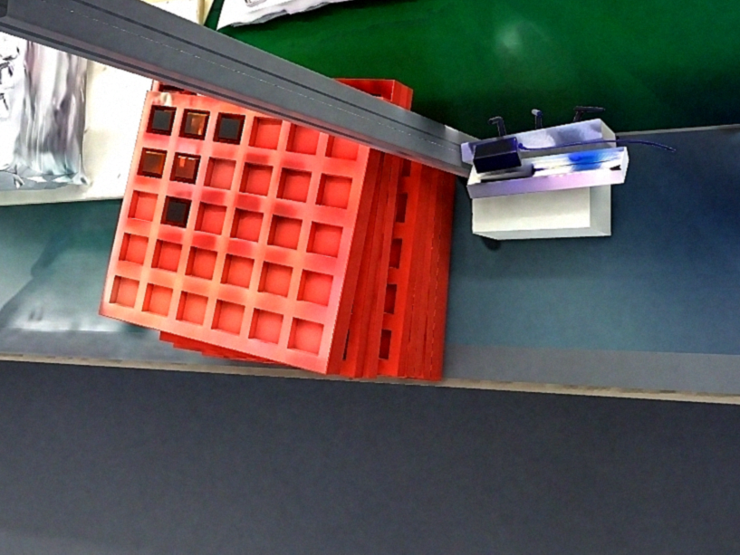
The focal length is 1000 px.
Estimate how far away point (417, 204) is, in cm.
151.2
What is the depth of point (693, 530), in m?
2.13
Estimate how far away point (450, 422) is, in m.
2.43
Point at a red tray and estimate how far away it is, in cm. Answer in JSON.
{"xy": [254, 231], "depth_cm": 150.7}
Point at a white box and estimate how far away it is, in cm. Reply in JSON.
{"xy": [580, 149], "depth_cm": 147.0}
